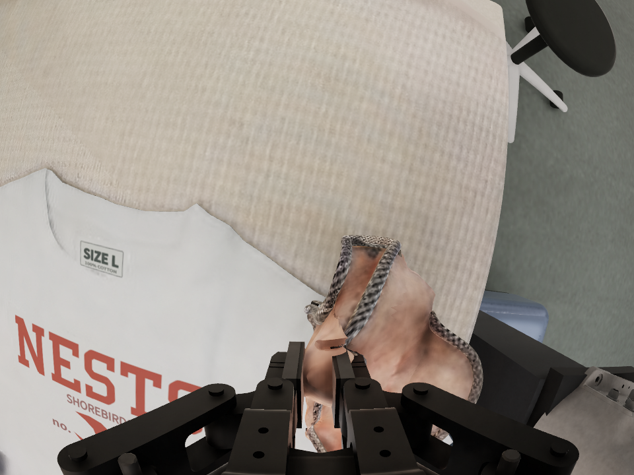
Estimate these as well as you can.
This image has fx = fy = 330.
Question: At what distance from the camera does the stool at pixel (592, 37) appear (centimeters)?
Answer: 55.1 cm

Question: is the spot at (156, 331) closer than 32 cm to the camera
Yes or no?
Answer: yes

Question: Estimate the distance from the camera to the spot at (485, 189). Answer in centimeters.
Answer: 26.8 cm

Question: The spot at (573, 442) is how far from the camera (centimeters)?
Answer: 22.1 cm

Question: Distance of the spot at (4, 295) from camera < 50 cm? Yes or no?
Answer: yes

